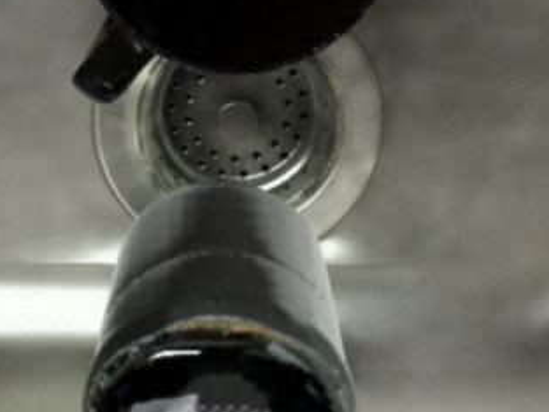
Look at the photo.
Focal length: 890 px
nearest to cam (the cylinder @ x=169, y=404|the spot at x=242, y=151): the cylinder @ x=169, y=404
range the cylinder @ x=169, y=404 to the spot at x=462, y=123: 0.314 m
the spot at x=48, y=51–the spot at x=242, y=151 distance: 0.096 m
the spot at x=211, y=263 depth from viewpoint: 0.076 m
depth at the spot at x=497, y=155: 0.371 m
